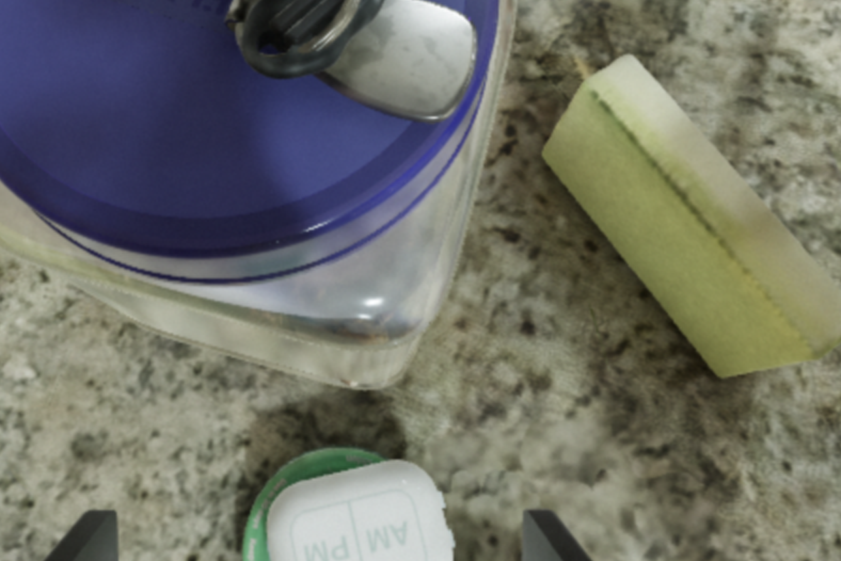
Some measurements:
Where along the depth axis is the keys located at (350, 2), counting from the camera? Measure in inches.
Roughly 4.9 inches
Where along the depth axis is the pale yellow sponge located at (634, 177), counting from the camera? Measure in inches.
Roughly 10.1 inches
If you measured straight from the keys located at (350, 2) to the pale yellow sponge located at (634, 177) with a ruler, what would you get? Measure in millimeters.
Roughly 170 millimeters
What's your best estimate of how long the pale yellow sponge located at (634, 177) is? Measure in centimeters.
Roughly 11.3 centimeters
